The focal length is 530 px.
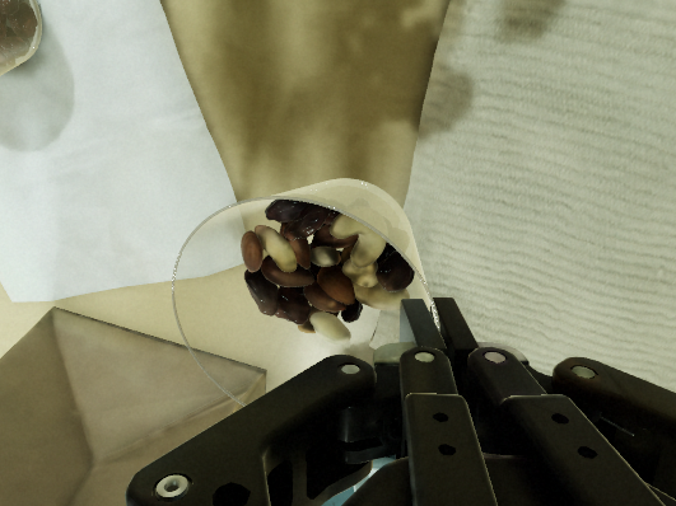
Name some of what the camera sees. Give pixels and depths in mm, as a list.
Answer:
- cashew (285, 262): 190 mm
- almond (252, 252): 186 mm
- dried cranberry (303, 229): 177 mm

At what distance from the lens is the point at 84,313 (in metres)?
0.375

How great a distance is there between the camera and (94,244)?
34.1 centimetres

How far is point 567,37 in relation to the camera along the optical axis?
0.754 ft

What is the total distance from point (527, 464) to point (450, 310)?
0.219 feet

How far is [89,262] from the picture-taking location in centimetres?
35.0

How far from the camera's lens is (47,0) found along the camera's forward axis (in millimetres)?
277

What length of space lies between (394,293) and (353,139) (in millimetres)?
104

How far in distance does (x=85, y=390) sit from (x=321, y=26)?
26.9cm

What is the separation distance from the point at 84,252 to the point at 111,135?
0.288 feet

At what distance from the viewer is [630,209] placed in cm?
25.0

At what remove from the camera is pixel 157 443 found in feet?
1.028

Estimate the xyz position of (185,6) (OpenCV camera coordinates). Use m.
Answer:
(-0.077, -0.125, 0.265)

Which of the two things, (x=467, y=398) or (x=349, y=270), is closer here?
(x=467, y=398)

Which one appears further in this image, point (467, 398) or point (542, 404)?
point (467, 398)

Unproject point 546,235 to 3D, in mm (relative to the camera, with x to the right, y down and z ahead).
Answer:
(105, -9, 266)

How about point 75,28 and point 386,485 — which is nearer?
point 386,485

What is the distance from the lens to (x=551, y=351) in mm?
296
